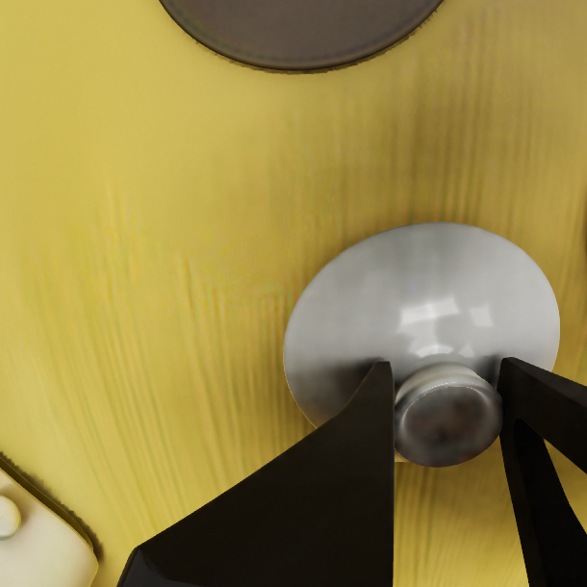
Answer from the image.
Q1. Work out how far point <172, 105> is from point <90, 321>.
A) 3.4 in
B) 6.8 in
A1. A

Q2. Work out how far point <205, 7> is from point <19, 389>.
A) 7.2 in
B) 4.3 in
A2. A

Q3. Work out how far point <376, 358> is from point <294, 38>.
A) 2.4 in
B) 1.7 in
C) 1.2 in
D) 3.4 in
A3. D

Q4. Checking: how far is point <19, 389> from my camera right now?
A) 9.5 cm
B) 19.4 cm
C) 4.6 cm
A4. B

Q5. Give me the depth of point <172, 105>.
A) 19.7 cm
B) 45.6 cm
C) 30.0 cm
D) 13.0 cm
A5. D

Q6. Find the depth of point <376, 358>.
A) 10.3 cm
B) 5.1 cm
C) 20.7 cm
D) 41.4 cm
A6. A

